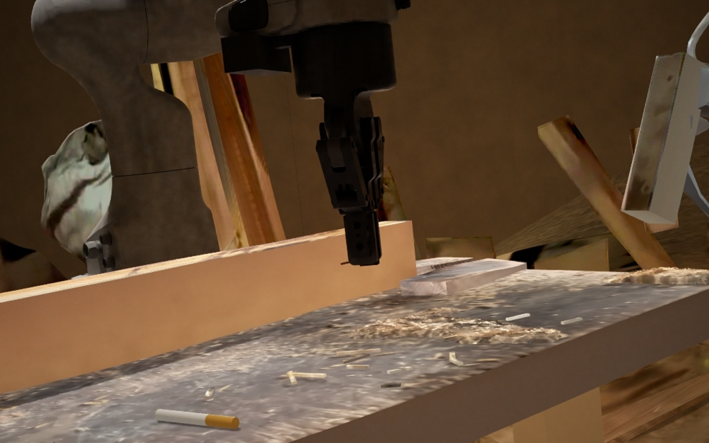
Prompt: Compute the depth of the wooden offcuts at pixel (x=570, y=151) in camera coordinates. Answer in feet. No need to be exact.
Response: I'd say 7 ft.

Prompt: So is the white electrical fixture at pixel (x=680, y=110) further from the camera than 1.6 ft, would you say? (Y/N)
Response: Y

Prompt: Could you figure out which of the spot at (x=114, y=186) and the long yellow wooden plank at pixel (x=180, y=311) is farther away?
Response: The spot at (x=114, y=186) is farther.

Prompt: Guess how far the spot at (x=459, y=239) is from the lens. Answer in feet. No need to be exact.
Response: The camera is 7 ft from the spot at (x=459, y=239).

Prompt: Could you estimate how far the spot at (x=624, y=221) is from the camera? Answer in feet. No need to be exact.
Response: It's roughly 7 ft from the lens.

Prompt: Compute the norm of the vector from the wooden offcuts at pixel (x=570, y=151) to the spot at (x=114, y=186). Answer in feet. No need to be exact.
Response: 4 ft

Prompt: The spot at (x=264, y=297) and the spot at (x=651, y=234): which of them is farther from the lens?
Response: It would be the spot at (x=651, y=234).

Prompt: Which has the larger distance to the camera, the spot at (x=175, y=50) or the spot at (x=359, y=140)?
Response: The spot at (x=175, y=50) is farther.

